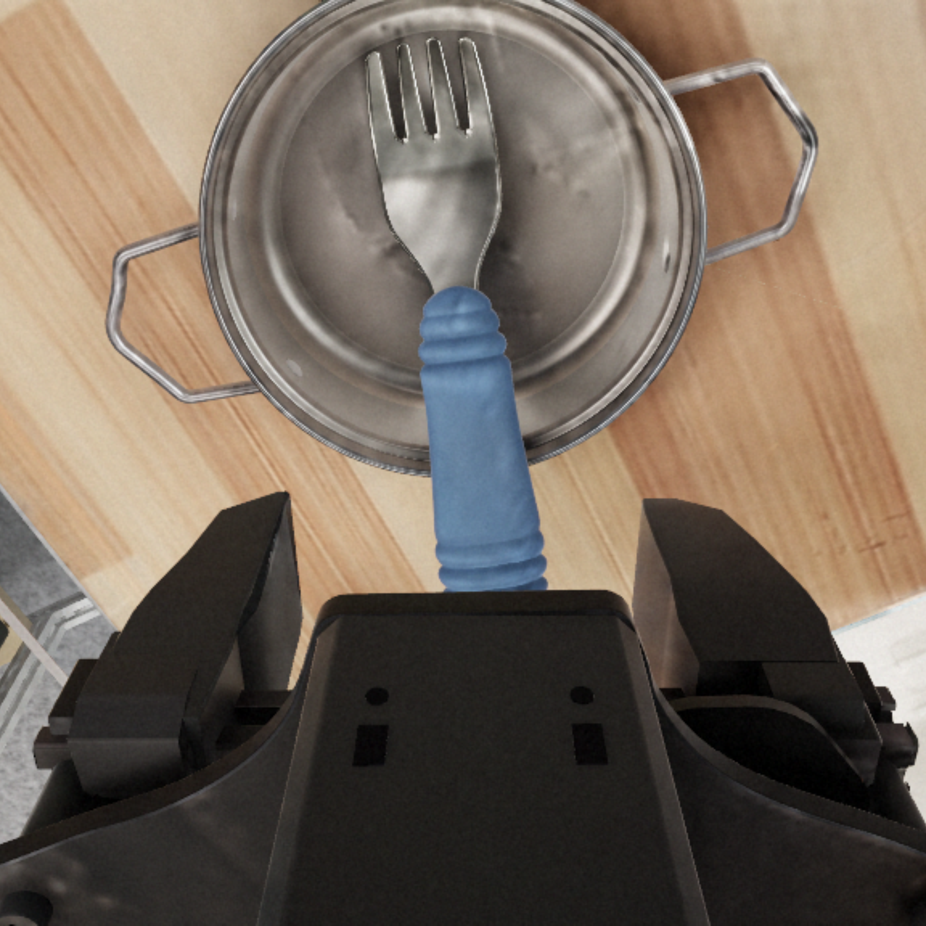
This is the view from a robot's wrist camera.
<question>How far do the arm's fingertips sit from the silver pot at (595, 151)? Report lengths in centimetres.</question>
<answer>10.3 centimetres from the fingertips.</answer>
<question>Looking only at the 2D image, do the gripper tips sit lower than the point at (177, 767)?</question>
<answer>No.</answer>
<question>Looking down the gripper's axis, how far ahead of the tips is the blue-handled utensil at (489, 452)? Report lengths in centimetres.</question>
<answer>5.0 centimetres in the pointing direction.</answer>
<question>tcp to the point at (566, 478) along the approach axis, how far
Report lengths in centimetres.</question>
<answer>Looks like 9.1 centimetres.</answer>
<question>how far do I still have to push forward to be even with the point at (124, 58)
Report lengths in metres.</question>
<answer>About 0.089 metres, forward only.</answer>
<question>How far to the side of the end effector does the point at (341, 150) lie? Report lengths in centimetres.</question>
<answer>2.6 centimetres left, roughly.</answer>
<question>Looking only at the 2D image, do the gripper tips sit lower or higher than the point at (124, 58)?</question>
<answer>In the 2D image, the gripper tips appear lower than the point at (124, 58).</answer>
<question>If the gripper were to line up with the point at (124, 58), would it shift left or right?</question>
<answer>Confirmed: left.</answer>
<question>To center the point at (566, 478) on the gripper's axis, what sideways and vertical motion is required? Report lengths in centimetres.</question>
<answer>You'd move 2.4 centimetres right and 3.4 centimetres down.</answer>
